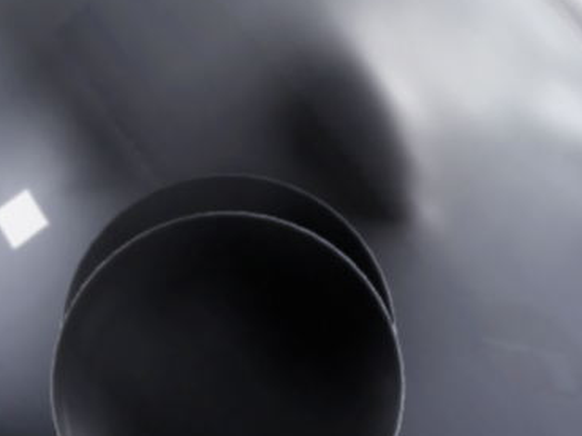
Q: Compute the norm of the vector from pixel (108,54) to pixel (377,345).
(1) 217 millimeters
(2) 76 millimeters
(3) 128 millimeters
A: 2
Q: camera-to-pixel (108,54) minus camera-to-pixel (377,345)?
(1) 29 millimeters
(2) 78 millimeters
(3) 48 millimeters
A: 1
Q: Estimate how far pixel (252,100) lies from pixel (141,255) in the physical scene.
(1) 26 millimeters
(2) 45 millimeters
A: 2
